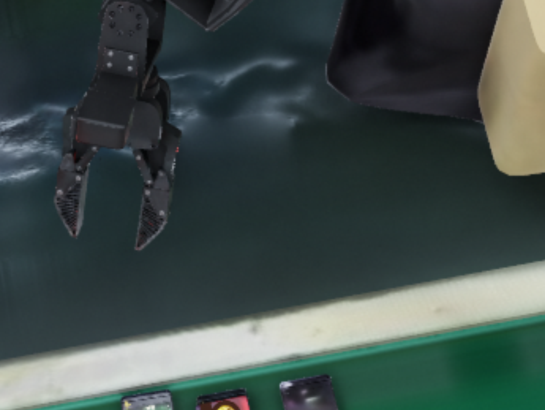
Query: Determine whether the point at <441, 79> is located at a distance greater than 1.2 metres from the camera.
Result: yes
Query: what is distance of the point at <76, 239> to the camera
Roughly is fine.
Result: 2.0 metres
Query: If I'm looking through this camera, how far away is the point at <239, 227>? Roughly is fine.
Result: 2.0 metres
Query: Length of the straight line joining the point at <187, 97> and the point at <76, 239>? Roughly is fine.
Result: 0.2 metres
Query: How far from the camera would you say the point at <471, 43> is? Roughly is fine.
Result: 1.9 metres
